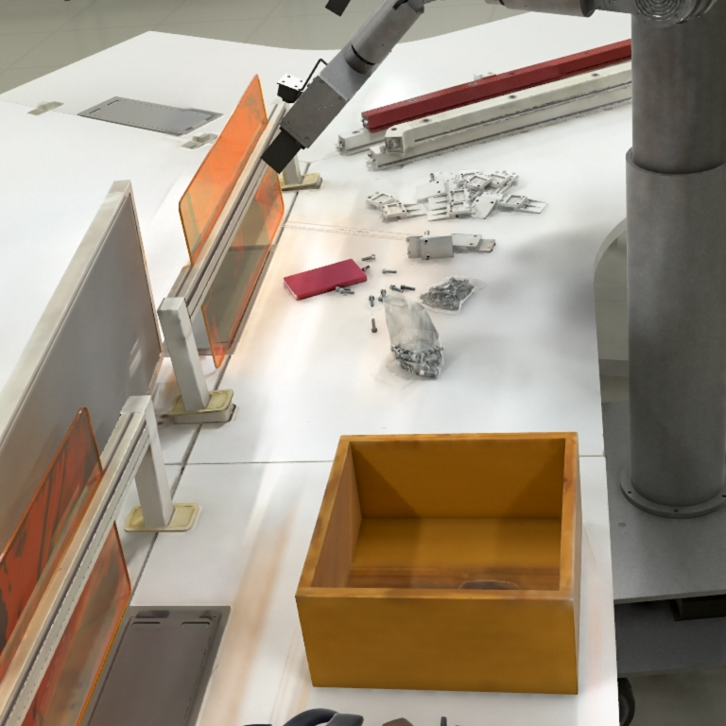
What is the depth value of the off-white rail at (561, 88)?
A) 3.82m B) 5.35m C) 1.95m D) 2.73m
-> D
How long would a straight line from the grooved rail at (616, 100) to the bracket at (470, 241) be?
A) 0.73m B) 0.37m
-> A
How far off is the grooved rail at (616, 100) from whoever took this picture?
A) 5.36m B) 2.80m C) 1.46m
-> B
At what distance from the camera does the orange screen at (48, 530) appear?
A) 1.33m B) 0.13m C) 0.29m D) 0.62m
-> A
